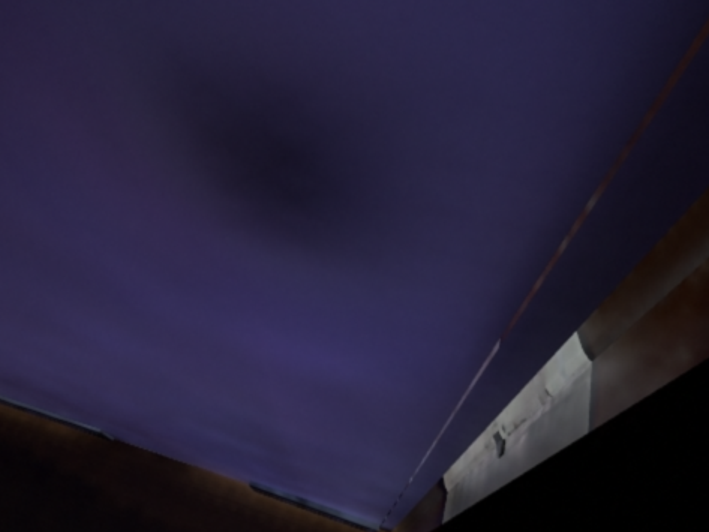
**How far off is the spot at (498, 80) from whoever took this picture in centimetres?**
15.9

**What margin of depth does the spot at (212, 483) have over the spot at (24, 89) in centimetres?**
104.2

**From the spot at (583, 294), how far is the spot at (83, 277) in centimetres?**
34.8

**How far from the camera would you say the spot at (583, 294) is in centimetres?**
23.8

**Work out how far the spot at (83, 277) is from the camera's viewpoint. I need it in centimetres.**
39.8

**Does the spot at (231, 450) appear closer to the camera than the spot at (254, 292) in this picture?**
nope

**Next, the distance between the spot at (212, 483) and the spot at (254, 292). I need it in centimetres.**
109.3

